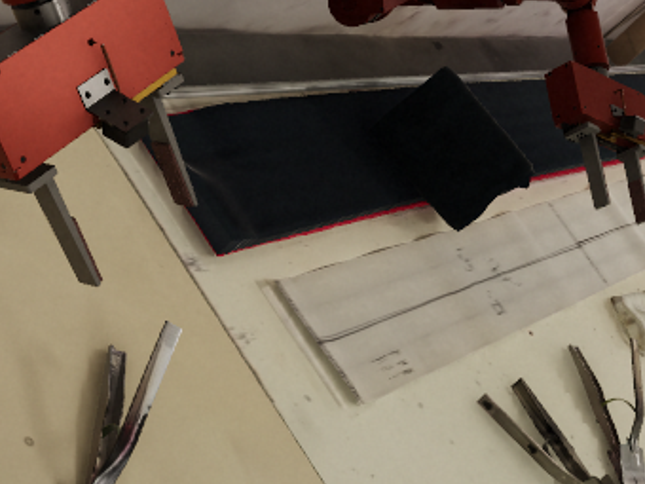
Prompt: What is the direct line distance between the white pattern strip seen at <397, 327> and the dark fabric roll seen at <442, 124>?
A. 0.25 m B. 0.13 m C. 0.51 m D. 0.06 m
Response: A. 0.25 m

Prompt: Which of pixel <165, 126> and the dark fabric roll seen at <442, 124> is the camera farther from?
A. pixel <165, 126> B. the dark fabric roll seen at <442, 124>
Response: B. the dark fabric roll seen at <442, 124>

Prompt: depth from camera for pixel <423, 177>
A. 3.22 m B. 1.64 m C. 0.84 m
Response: B. 1.64 m

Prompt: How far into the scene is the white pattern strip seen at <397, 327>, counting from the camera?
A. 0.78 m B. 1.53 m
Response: B. 1.53 m

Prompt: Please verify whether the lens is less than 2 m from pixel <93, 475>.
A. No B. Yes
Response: B. Yes

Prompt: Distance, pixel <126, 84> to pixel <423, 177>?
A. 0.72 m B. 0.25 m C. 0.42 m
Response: A. 0.72 m

